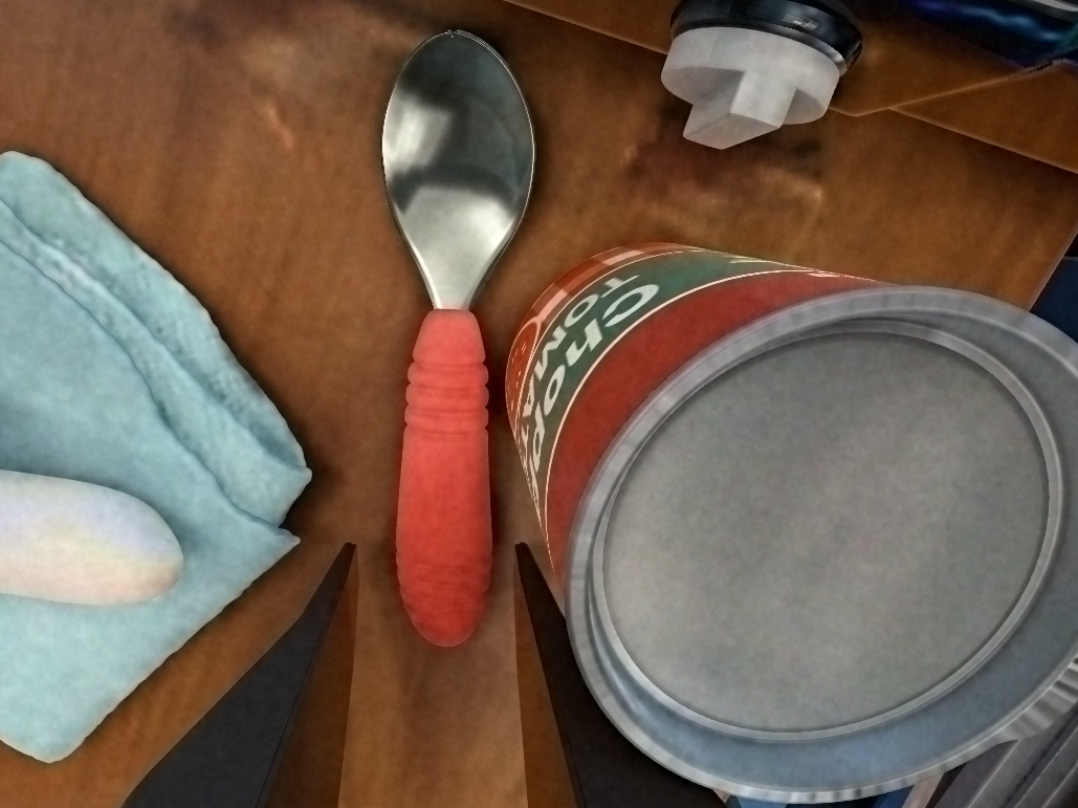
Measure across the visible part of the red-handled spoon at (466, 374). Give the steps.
Real size ≈ 12.5 cm
Edges: (453, 31), (477, 624)
Size in pixels = √((477 - 453)² + (624 - 31)²) = 593 px
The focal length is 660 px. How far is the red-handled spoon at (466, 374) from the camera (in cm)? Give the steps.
Distance from the camera = focal length × real size / size in pixels = 660 × 12.5 / 593 = 13.9 cm
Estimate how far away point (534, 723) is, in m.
0.127
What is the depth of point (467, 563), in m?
0.147
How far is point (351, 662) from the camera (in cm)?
14.9
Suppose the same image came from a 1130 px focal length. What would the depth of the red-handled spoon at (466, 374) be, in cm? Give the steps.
Distance from the camera = focal length × real size / size in pixels = 1130 × 12.5 / 593 = 23.8 cm
